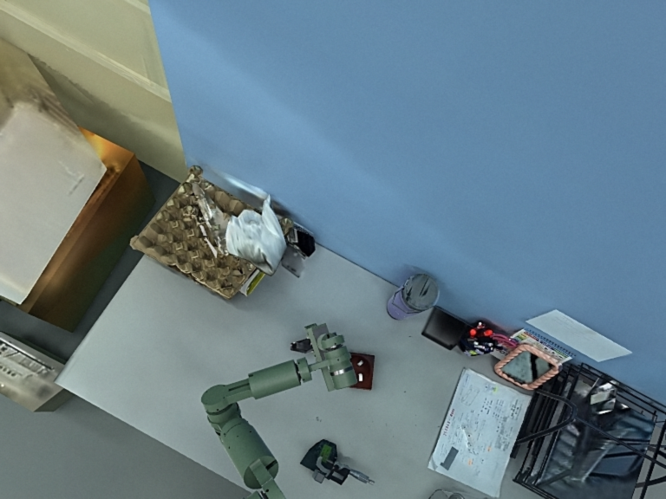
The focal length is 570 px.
**Where along the depth axis is the dark tapered device stand at (317, 462), counting from the camera? In metres, please. Roughly is fine. Number only.**
1.5

**Find the distance between pixel (659, 57) and the camera. In metres, please. Roughly is fine. Number only.**
0.6

**Based on this photo, what's the distance between the crumpled white sheet at (261, 248) and the pink rope framed mirror at (519, 365)? In metres, please. Roughly is fine. Number only.**
0.8

**Is the distance from the camera to pixel (427, 152) smaller than the distance from the camera to the pink rope framed mirror at (519, 365)?**
Yes.

